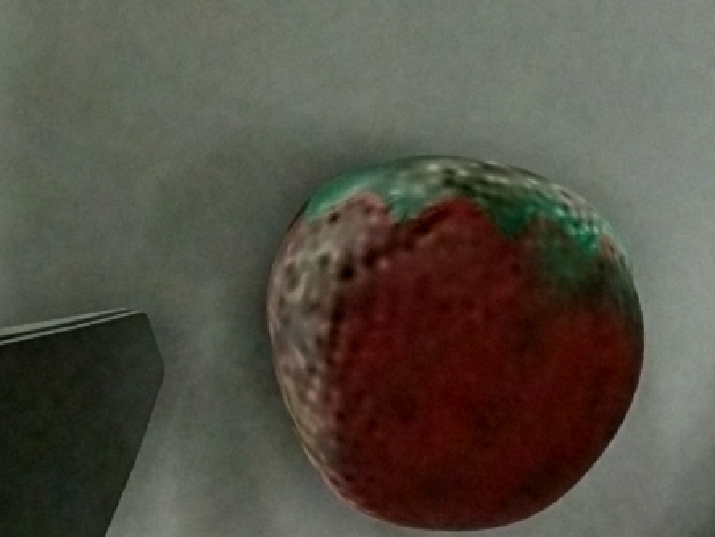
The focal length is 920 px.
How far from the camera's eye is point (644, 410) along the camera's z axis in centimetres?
14.1

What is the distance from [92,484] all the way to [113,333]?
0.63 inches

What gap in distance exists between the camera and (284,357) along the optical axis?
0.11 m

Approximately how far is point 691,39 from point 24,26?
10.0cm

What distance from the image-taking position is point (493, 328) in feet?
0.32

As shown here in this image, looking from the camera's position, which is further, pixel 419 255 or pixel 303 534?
pixel 303 534

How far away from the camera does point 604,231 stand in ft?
0.37

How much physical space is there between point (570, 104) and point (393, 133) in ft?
0.09

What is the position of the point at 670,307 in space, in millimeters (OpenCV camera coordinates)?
(49, 6, 141)

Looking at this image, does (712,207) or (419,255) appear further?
(712,207)

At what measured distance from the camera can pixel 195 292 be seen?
0.13 meters

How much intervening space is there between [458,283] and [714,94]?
0.07 metres

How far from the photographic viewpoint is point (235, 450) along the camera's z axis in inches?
5.32

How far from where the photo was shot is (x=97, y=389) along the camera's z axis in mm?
104

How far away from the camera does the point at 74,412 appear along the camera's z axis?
10.0cm

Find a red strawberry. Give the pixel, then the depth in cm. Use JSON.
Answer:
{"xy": [514, 345], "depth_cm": 9.8}

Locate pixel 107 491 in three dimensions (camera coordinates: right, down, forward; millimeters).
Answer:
(-27, 24, 109)
